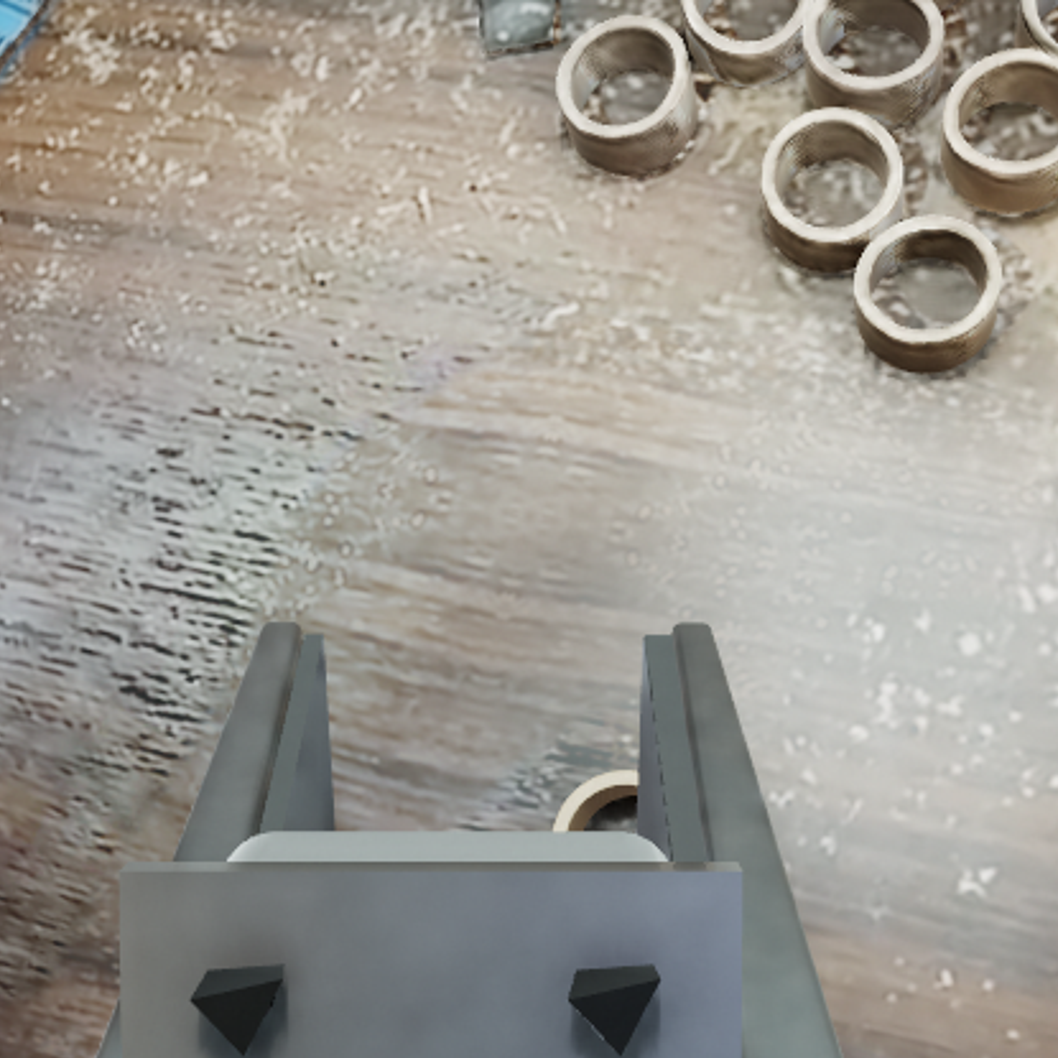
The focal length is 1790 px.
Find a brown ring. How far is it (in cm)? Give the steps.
Pixel: (1005, 197)
Edge pixels: (1015, 49), (1015, 213)
Span in pixels = 213 - 49 = 164 px
True span ≈ 2.3 cm
Depth = focal length × true span / span in pixels = 1790 × 2.3 / 164 = 25.1 cm
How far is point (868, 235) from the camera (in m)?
0.26
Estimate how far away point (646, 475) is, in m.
0.27
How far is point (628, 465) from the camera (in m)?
0.27
